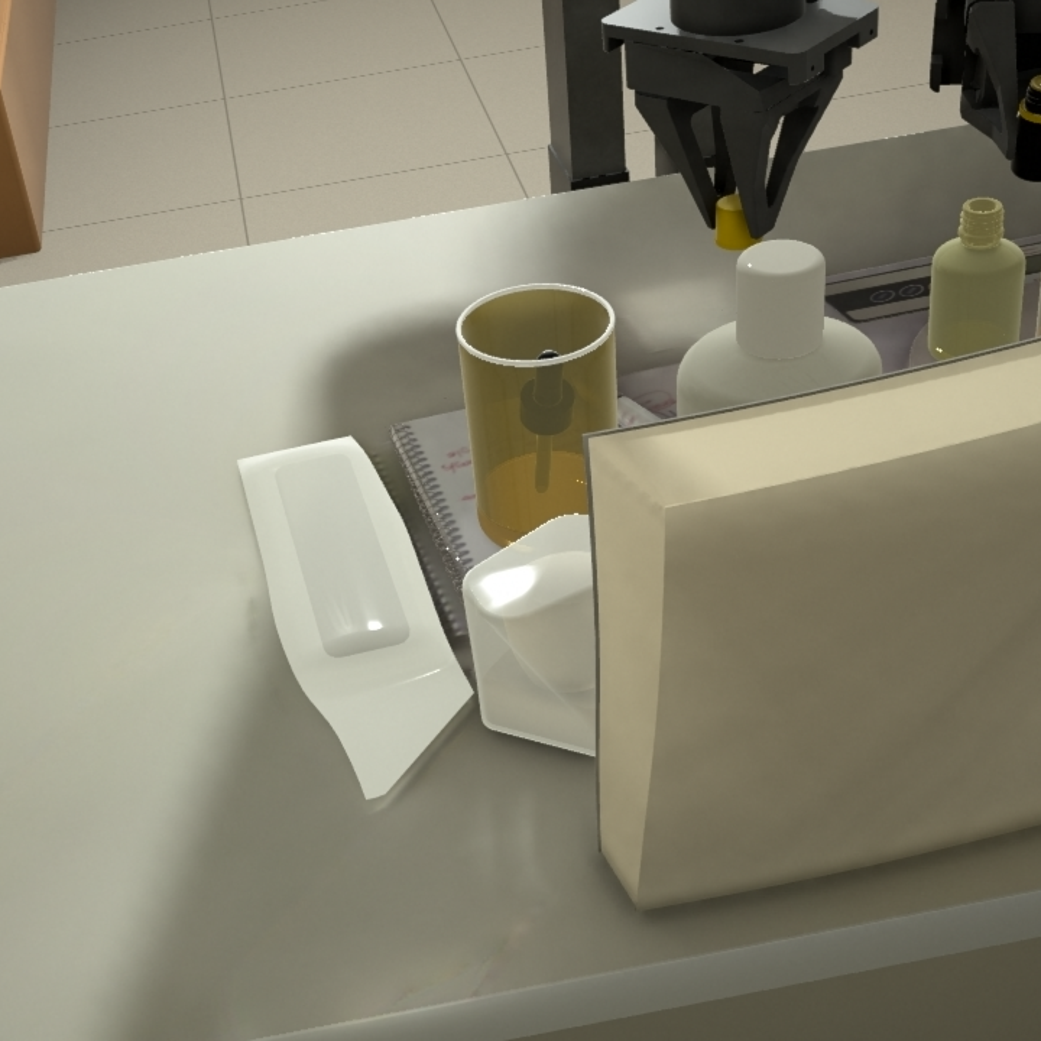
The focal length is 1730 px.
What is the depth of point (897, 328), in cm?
85.2
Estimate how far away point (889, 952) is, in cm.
60.4
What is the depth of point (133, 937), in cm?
62.9
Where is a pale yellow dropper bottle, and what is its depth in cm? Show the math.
Pixel: (982, 313)
Edge pixels: (931, 277), (1023, 282)
Size in the image = √((1023 − 931)² + (282 − 277)²) = 92 px
Actual size ≈ 3.9 cm
Depth = focal length × actual size ÷ size in the image = 1730 × 3.9 ÷ 92 = 73.3 cm
